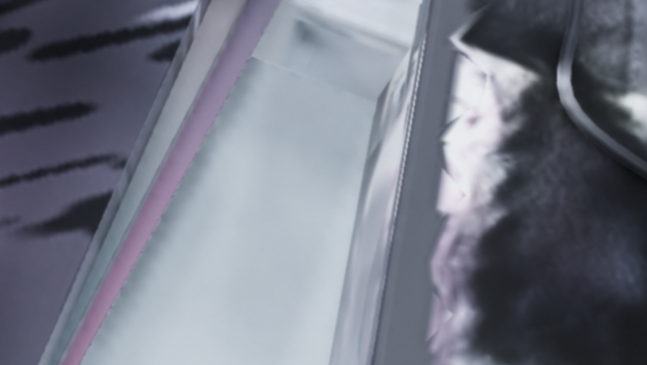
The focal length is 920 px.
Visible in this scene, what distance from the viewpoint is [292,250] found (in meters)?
0.557

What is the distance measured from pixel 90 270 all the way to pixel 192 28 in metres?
0.115

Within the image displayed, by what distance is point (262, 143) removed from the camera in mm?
572

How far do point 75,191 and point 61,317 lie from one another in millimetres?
51

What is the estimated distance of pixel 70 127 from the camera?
38.1cm

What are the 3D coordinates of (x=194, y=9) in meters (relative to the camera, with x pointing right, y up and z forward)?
(-0.057, 0.076, 0.403)

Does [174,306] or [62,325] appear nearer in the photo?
[62,325]

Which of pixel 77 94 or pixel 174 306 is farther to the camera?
pixel 174 306

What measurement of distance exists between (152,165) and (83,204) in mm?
49

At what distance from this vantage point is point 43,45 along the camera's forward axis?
388 mm

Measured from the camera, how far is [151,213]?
0.423m

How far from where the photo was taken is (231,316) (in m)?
0.541

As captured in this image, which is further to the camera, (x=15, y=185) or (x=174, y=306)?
(x=174, y=306)

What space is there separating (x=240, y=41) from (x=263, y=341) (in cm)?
18.5

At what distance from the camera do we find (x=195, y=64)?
0.430m

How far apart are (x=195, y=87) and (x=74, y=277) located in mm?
110

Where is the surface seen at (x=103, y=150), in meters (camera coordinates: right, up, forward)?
(-0.092, 0.013, 0.380)

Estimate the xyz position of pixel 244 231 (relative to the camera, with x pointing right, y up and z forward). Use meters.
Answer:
(-0.048, -0.030, 0.555)

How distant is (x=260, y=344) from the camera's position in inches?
21.24

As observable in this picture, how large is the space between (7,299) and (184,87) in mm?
126

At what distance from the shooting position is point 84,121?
1.253 feet
